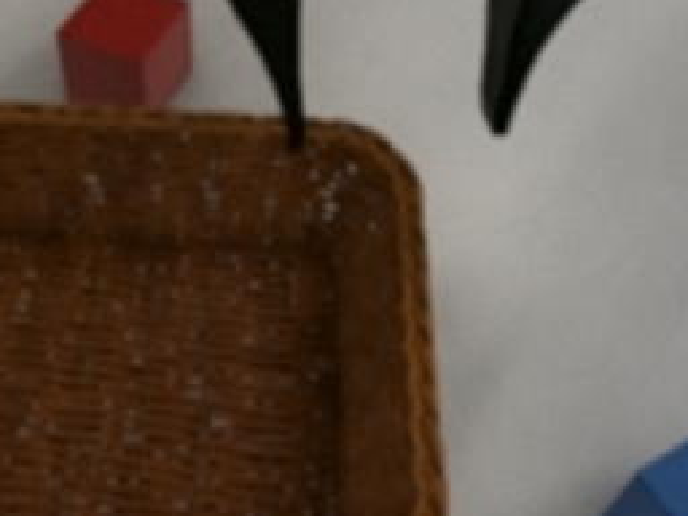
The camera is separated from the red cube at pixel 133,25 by 0.440 meters.
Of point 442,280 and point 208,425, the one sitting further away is point 442,280.
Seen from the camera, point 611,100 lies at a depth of 0.508 meters.
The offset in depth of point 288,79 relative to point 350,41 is -0.183 meters.
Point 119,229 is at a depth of 0.423 meters.
